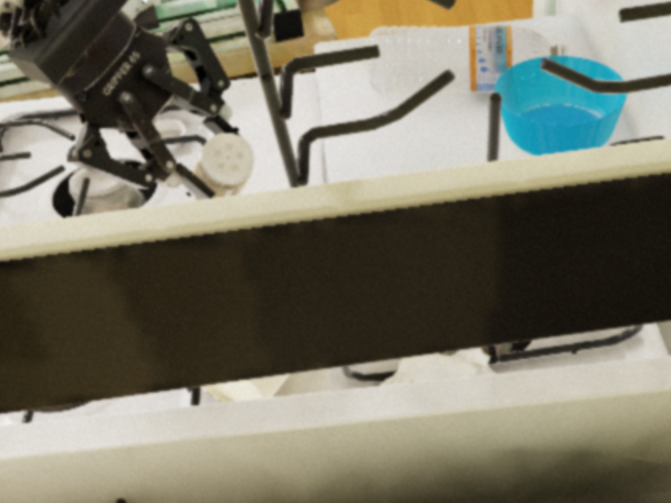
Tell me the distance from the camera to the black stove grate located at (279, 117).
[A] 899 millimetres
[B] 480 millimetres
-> B
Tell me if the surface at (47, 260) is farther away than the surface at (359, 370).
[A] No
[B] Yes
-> A
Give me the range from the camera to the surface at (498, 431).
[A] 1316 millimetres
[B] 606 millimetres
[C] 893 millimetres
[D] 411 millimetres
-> B
